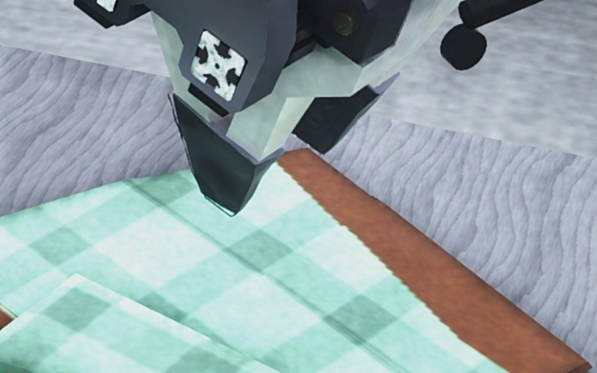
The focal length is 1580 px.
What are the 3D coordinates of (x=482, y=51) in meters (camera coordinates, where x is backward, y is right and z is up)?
(-2.025, 0.236, 0.173)

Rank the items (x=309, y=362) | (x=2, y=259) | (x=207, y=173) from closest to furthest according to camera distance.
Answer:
(x=207, y=173) → (x=309, y=362) → (x=2, y=259)

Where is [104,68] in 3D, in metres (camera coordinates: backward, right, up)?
(-0.532, -0.066, 0.040)

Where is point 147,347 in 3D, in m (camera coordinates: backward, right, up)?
(-0.396, -0.038, -0.040)

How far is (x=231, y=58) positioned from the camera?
28.4 centimetres

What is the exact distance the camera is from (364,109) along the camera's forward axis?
39.4cm

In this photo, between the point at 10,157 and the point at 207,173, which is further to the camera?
the point at 10,157

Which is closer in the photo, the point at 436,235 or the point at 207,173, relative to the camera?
the point at 207,173

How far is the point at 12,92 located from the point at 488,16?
1.51 m

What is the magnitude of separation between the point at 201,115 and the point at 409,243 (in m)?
0.12

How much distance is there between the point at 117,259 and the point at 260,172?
0.10 m

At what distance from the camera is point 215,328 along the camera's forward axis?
42.6 cm

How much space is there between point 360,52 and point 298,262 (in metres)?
0.16

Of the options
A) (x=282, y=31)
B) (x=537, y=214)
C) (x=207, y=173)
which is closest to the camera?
(x=282, y=31)

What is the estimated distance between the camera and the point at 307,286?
440 millimetres

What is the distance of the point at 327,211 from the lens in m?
0.47

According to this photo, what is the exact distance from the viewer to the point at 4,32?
207.3 cm

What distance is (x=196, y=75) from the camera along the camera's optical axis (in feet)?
0.95

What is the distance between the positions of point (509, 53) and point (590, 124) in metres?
0.18

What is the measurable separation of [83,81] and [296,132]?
14.3cm

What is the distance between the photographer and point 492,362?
1.373ft

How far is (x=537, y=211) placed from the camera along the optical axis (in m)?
0.48
